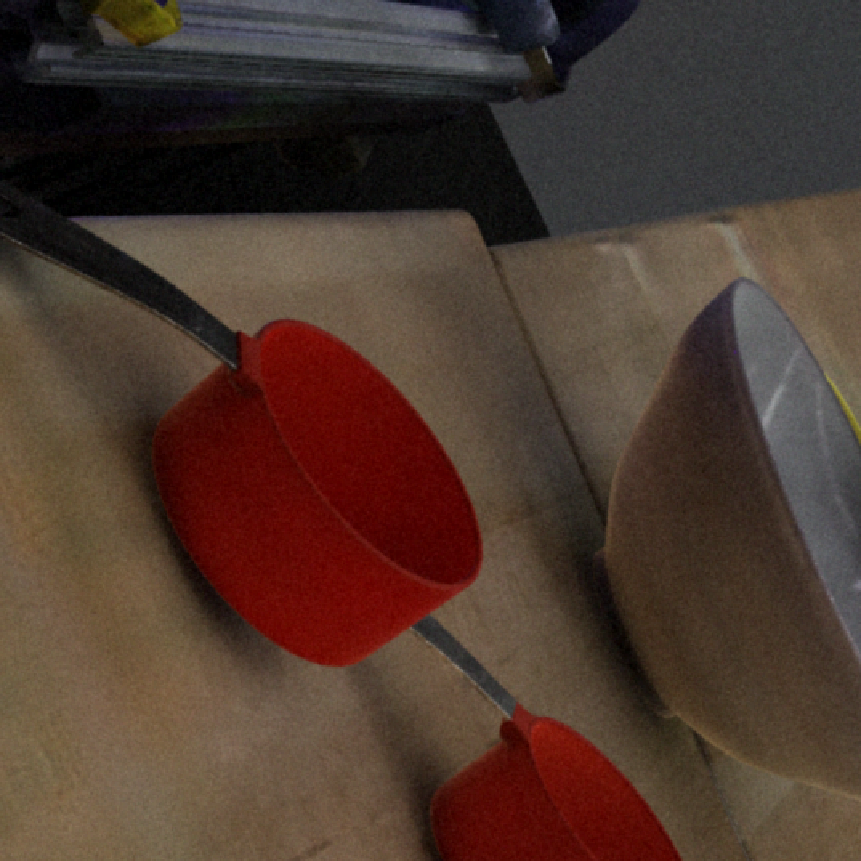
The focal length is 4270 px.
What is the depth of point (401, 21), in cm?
144.6
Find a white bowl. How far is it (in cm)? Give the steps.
Location: (826, 608)
Edge pixels: (667, 363), (838, 793)
Size in the image = √((838 - 667)² + (793 - 363)²) = 463 px
Physical size ≈ 13.8 cm
Distance = focal length · physical size / size in the image = 4270 · 13.8 / 463 = 127.3 cm
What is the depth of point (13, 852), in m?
0.77
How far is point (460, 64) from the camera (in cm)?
150.5
